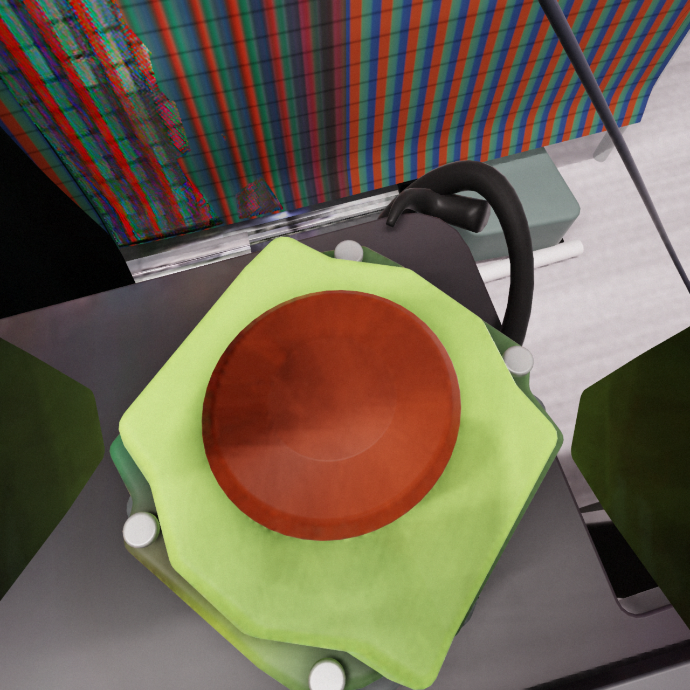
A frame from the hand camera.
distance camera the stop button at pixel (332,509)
~84 mm

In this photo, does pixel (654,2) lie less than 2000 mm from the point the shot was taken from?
yep

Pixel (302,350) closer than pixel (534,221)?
yep

